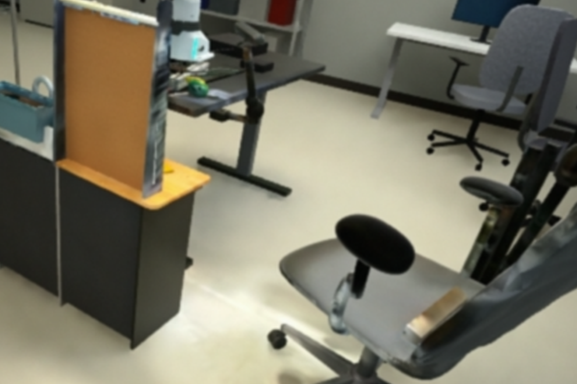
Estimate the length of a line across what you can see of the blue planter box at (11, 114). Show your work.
Physical size ≈ 14.3 cm
Endpoints: (6, 129), (22, 88)
Size in pixels = √((22 − 6)² + (129 − 88)²) = 44 px
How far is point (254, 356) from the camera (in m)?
1.81
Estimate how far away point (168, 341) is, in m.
1.82
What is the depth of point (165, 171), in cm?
162.7
